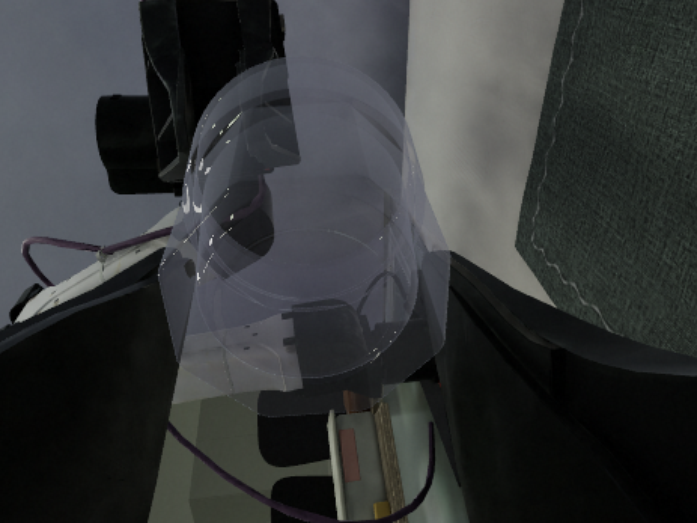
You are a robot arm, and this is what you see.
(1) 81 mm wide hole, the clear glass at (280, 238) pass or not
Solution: yes
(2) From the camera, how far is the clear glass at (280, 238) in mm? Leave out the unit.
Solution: 108
